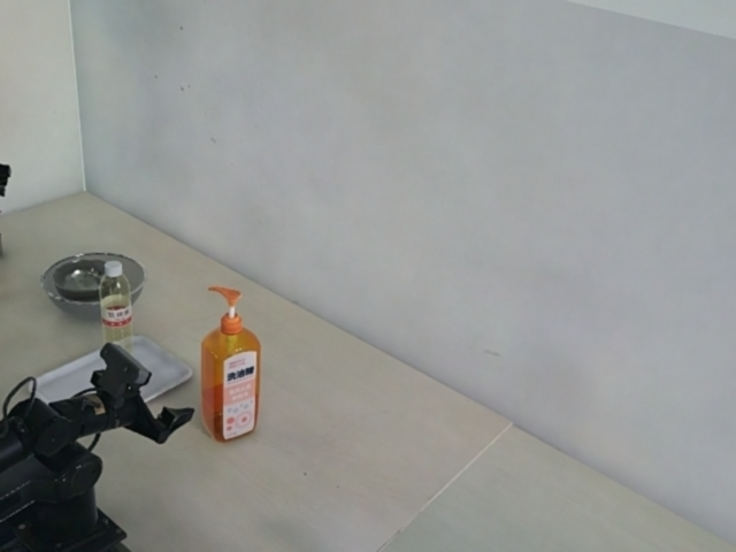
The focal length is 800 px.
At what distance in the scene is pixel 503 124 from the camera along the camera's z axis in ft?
4.41

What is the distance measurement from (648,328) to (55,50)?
1.58 m

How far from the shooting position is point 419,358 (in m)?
1.66

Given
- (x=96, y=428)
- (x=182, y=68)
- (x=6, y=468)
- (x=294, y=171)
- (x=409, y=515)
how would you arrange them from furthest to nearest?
(x=182, y=68)
(x=294, y=171)
(x=409, y=515)
(x=96, y=428)
(x=6, y=468)

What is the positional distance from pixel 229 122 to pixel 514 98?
0.72 m

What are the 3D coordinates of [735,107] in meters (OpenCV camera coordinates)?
(0.511, -0.234, 1.106)

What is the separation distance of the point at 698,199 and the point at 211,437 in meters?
0.91

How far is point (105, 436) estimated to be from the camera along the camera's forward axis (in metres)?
1.41

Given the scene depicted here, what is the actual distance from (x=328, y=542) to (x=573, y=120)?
77.2 cm

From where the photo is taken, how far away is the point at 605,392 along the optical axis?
1.40 meters

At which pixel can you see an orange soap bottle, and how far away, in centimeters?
(236,412), 139.9 centimeters

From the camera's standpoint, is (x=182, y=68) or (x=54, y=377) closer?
(x=54, y=377)

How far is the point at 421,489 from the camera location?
1.37 m

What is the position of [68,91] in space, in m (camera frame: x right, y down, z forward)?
(-0.788, -0.486, 2.092)

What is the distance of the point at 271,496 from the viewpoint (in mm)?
1324

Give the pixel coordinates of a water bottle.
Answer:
[115, 309]

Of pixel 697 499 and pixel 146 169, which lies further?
pixel 146 169

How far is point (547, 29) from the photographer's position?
1.24 m

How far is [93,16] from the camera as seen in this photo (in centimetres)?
195.4
